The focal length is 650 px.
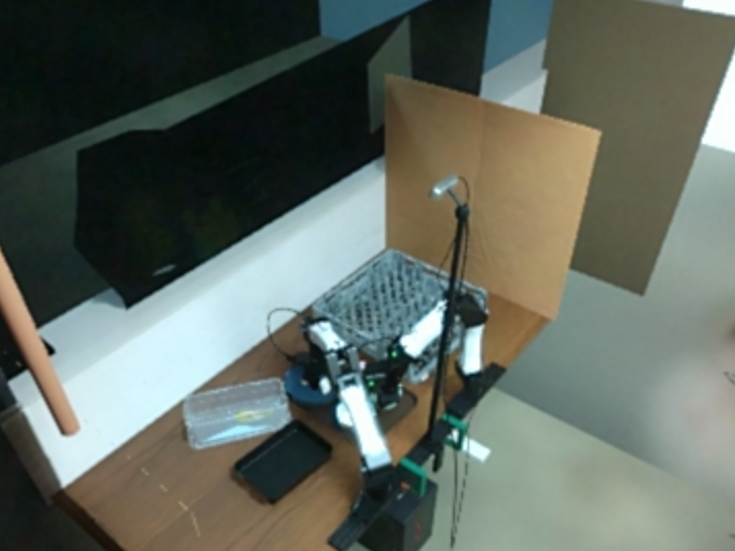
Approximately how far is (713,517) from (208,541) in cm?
211.6

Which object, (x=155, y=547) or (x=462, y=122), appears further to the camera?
(x=462, y=122)

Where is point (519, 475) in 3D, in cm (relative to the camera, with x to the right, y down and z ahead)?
(67.5, 89.1, 279.5)

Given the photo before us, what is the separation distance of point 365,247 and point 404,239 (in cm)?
17.1

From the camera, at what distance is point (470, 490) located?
2.733 m

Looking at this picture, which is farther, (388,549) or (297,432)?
(388,549)

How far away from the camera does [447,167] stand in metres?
2.442

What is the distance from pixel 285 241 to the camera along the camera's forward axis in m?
2.302

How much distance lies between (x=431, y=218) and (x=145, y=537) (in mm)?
1575

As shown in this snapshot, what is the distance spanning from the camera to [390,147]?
256.7 cm

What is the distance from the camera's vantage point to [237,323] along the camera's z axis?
2252 millimetres

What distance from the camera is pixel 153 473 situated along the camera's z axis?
1.906 metres

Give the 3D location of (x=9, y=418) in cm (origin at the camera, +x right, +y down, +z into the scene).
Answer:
(-93.7, 37.3, 163.8)

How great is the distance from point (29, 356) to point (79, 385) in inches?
28.04

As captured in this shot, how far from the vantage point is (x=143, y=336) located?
6.285 ft

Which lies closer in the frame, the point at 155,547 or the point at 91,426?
the point at 155,547

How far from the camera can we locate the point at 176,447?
198.9 cm

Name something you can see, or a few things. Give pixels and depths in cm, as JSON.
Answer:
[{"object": "clear plastic bin", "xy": [204, 414], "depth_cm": 208.1}, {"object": "black tray", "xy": [297, 451], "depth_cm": 197.5}]
